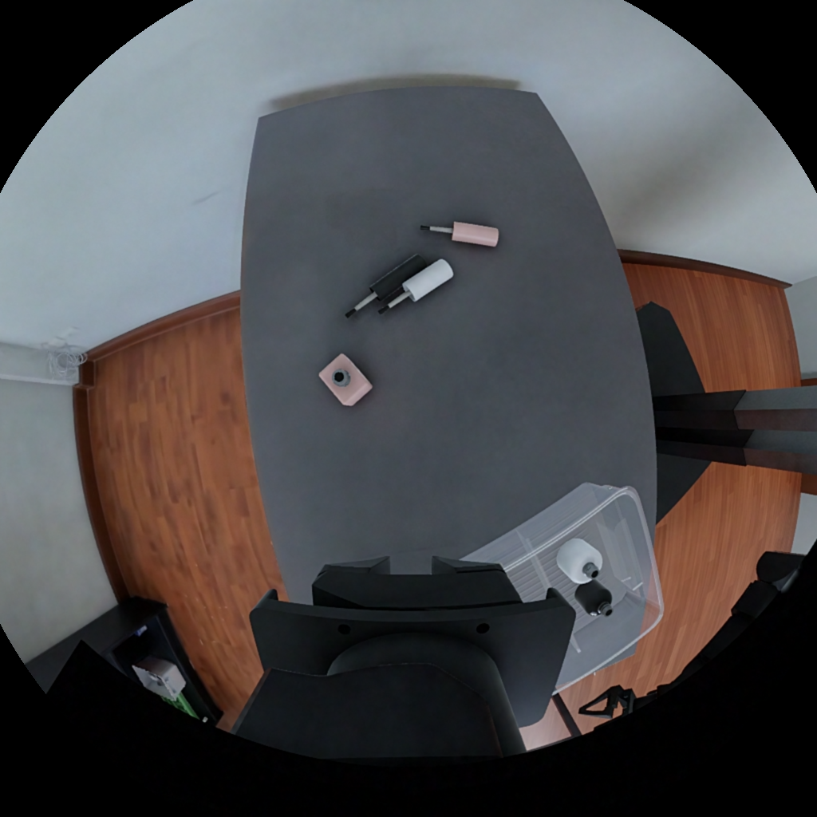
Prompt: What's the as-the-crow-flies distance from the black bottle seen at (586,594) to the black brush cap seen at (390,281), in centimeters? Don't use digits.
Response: Thirty-four centimetres.

